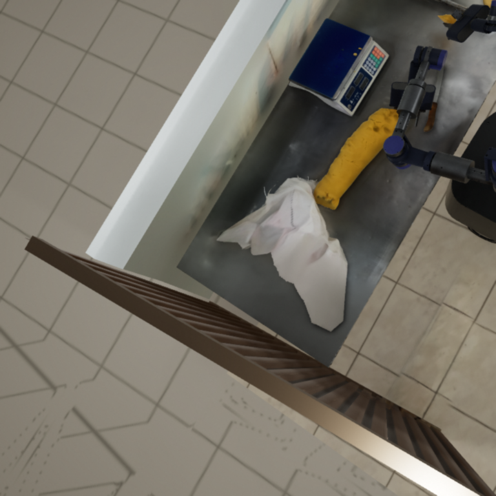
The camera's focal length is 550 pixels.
Operator: how wide is the scale weighing pan at (314, 74), more than 0.1 meters?
A) Yes B) No
Robot: A
